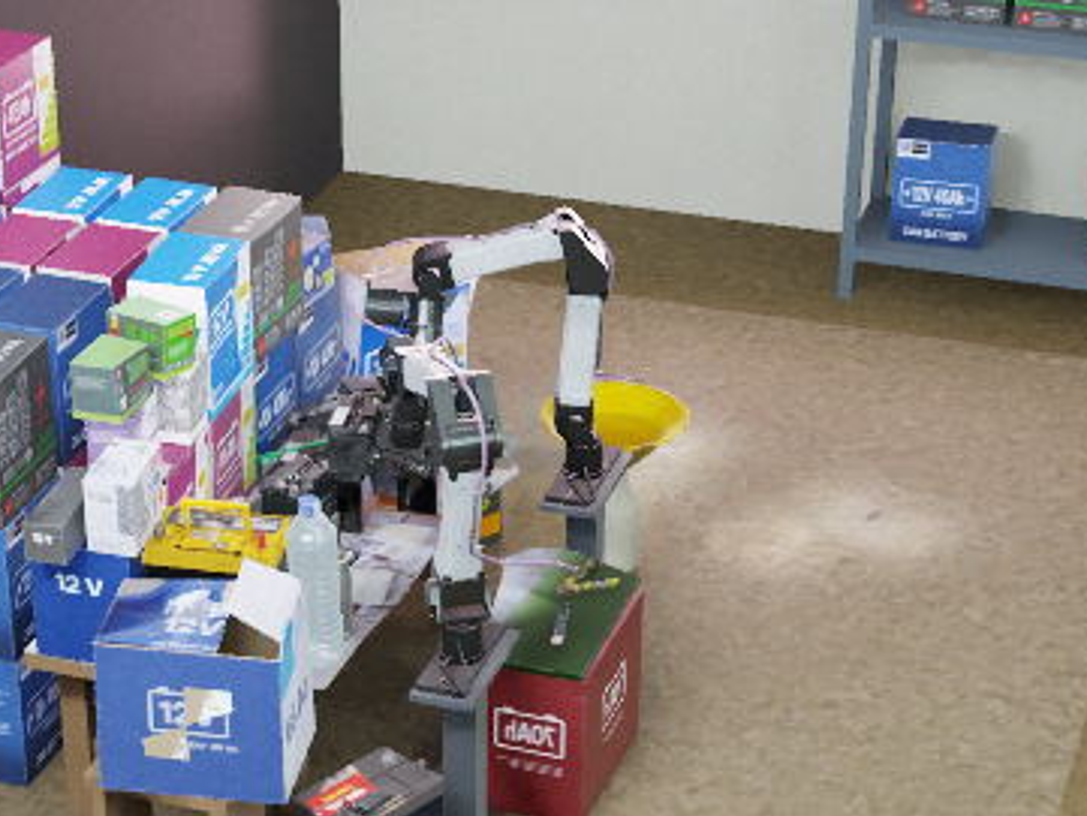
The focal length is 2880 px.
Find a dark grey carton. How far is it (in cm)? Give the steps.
Location: (272, 239)
Endpoints: (225, 189), (300, 322)
Span in the image = sqrt((300 - 225)**2 + (322 - 189)**2) = 153 px
Real span ~ 25.0 cm
Depth = focal length * real span / span in the image = 2880 * 25.0 / 153 = 470.6 cm
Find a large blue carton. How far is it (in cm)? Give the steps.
Location: (215, 675)
Endpoints: (198, 581), (209, 797)
Span in the image = sqrt((209 - 198)**2 + (797 - 581)**2) = 216 px
Real span ~ 31.0 cm
Depth = focal length * real span / span in the image = 2880 * 31.0 / 216 = 413.3 cm
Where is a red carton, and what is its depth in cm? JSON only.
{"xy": [528, 757], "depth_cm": 448.7}
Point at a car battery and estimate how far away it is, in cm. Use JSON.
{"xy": [368, 811], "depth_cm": 418.0}
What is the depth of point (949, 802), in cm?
456.3
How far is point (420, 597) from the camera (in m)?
5.150
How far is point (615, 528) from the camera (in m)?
5.153
